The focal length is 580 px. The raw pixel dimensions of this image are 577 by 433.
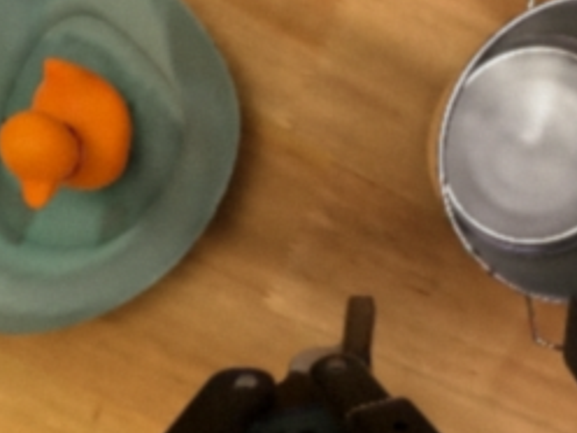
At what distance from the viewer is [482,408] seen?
0.840ft

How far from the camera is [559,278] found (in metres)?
0.20

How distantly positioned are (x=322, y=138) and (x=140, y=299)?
0.359 feet

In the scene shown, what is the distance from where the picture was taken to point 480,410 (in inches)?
10.10

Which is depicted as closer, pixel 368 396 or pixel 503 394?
pixel 368 396

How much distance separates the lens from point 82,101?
0.23 m

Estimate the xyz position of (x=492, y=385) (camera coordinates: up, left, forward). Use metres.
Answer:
(-0.078, -0.095, 0.254)

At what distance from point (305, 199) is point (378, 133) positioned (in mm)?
42

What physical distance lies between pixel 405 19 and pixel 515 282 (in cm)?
11.9

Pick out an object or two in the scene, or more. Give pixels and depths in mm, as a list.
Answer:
- orange duck toy (87, 136): 235 mm

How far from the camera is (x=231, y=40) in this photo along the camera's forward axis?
0.25 metres

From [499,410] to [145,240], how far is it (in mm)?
176

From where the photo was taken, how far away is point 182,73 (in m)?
0.24

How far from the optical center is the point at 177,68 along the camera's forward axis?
0.24m

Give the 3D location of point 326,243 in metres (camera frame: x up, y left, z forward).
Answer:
(-0.012, -0.018, 0.256)

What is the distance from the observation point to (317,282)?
259 mm

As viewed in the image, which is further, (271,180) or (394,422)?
(271,180)

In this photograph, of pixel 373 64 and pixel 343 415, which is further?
pixel 373 64
